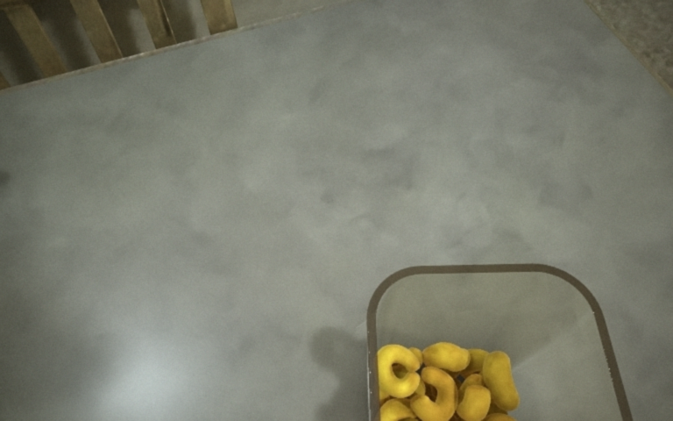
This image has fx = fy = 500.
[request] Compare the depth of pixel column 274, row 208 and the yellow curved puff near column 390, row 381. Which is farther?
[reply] Pixel column 274, row 208
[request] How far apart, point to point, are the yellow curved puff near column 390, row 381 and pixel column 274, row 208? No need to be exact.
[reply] About 18cm
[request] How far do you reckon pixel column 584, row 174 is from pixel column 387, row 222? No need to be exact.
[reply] About 18cm
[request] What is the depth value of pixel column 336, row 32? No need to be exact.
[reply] About 52cm
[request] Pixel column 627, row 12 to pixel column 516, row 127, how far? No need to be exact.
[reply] About 150cm
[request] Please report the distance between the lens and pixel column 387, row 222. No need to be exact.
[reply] About 41cm
